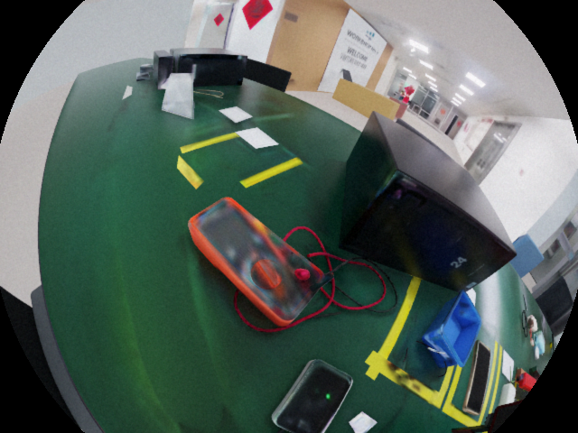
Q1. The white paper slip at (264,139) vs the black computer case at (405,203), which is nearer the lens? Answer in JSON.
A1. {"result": "black computer case"}

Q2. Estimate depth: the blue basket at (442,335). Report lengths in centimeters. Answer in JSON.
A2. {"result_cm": 22}

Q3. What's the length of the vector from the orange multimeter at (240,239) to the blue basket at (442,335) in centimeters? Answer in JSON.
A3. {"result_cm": 34}

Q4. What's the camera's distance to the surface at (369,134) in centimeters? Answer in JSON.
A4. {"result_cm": 41}

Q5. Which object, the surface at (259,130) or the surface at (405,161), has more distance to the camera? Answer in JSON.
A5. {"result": "surface at (259,130)"}

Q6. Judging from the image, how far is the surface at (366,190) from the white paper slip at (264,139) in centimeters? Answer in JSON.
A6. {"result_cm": 34}

